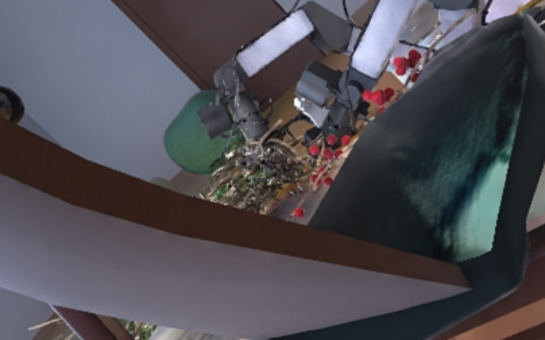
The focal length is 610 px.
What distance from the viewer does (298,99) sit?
1215 mm

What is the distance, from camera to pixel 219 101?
52.18 inches

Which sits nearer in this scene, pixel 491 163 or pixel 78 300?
pixel 78 300

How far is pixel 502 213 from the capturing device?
1.055 ft

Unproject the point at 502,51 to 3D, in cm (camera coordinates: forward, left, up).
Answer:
(43.2, -15.9, 8.1)

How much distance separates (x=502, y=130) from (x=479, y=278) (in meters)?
0.10

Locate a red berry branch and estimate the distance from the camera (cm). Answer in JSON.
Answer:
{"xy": [382, 96], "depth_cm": 57.7}

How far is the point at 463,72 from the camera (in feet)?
1.44

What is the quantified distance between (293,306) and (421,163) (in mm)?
147

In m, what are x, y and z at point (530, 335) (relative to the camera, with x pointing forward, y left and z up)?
(0.756, -0.320, -0.205)

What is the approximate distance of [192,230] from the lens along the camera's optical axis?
0.17 metres

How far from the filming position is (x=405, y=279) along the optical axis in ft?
0.84

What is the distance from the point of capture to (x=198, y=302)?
0.26 m

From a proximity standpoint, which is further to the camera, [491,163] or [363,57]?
[363,57]

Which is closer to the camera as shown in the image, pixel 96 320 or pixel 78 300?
pixel 78 300

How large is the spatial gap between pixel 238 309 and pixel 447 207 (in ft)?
0.45

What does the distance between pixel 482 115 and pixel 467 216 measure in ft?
0.29

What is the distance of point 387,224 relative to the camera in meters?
0.35
